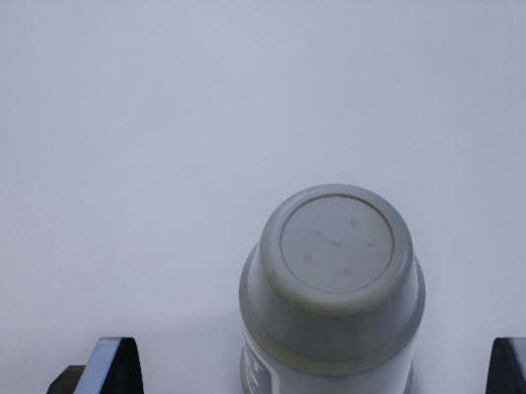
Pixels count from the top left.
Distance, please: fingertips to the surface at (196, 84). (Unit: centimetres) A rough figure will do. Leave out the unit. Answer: 12
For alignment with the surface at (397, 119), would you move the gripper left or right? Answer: right
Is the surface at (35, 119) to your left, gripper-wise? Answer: yes
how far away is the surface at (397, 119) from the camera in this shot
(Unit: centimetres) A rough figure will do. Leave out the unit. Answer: 23
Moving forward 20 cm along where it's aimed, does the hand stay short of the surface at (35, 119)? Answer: no
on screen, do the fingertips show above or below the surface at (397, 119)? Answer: below
